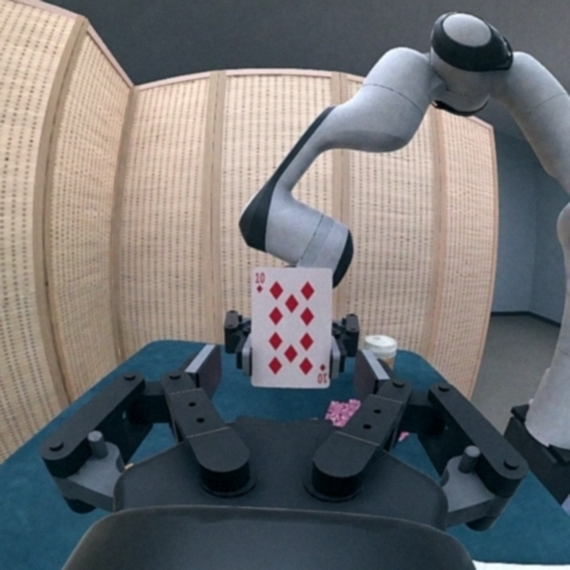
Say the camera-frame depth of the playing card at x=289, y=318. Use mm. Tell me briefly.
200 millimeters or so.
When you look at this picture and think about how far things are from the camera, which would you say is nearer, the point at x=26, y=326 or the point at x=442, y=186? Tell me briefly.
The point at x=26, y=326, by the look of it.
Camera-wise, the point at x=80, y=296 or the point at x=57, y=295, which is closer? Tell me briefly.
The point at x=57, y=295, I think.
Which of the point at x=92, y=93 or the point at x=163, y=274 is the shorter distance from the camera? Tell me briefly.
The point at x=92, y=93 sits closer.
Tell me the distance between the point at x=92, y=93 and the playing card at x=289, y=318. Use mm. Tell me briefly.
About 1073 millimeters, straight-line.
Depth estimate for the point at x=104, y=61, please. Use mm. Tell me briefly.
Roughly 674 millimeters from the viewpoint.
